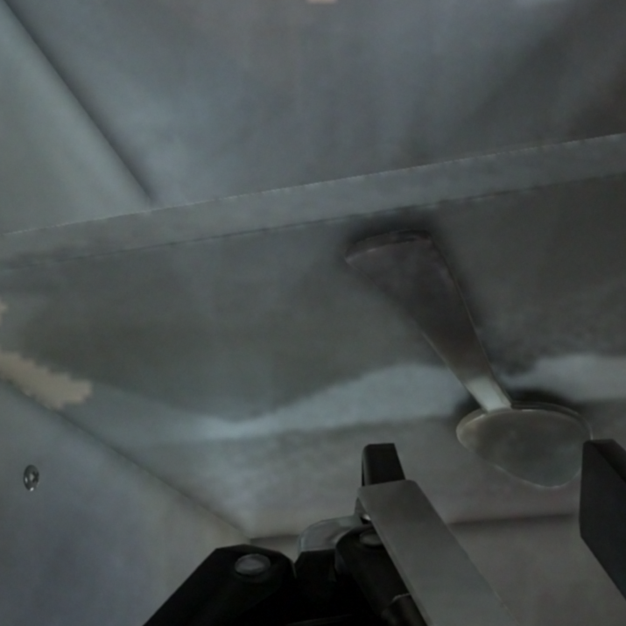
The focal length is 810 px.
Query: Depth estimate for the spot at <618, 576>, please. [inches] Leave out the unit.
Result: 5.8
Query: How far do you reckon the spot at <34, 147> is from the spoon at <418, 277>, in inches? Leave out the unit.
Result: 5.6
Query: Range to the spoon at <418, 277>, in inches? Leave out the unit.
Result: 6.6
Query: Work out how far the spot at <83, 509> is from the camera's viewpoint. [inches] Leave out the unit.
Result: 9.9
